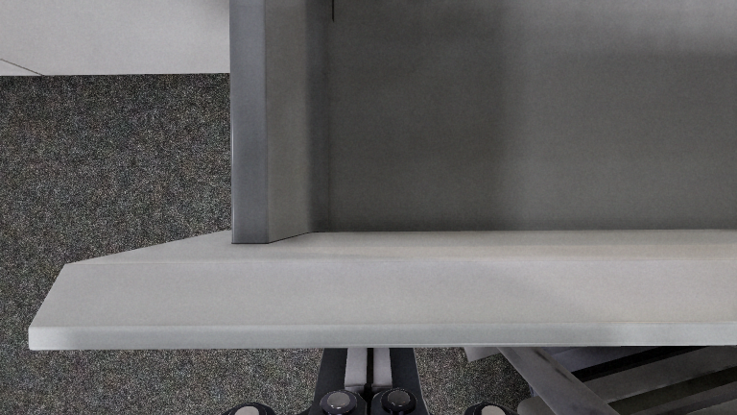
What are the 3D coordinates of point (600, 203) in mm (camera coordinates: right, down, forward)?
(113, -2, 246)

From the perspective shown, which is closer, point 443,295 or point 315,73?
point 443,295

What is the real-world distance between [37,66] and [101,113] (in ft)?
0.62

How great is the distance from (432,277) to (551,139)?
15.1 cm

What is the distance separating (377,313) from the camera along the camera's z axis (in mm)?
116

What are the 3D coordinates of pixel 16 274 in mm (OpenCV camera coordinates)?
(-661, 125, 949)

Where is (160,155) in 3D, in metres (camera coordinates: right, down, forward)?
(-0.389, -0.098, 0.946)

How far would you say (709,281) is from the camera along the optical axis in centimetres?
12.2

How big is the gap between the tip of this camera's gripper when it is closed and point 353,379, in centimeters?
3.7

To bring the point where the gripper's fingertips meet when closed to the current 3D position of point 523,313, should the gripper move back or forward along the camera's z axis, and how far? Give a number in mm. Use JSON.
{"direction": "back", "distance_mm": 36}

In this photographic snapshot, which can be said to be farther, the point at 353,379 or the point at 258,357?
the point at 258,357

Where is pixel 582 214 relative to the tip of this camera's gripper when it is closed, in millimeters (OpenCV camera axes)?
(105, -38, 94)

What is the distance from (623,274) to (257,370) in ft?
3.01

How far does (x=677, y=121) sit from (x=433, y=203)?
0.13m

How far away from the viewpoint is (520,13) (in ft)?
0.80

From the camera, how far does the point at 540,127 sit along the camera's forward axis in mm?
246

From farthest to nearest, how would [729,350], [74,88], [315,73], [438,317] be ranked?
[74,88] > [729,350] > [315,73] > [438,317]

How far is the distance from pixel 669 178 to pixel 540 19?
3.91 inches

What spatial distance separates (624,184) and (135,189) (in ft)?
2.95

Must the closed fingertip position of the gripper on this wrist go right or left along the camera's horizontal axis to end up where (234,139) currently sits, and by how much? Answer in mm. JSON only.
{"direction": "left", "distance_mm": 48}

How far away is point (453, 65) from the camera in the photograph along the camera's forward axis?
245mm

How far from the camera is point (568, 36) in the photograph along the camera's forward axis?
9.66 inches

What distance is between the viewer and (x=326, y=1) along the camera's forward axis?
0.807 ft

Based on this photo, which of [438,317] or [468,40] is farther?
[468,40]

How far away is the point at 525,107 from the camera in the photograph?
24.6cm

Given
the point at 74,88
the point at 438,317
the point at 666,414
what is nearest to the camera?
the point at 438,317

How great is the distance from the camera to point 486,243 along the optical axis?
6.99 inches
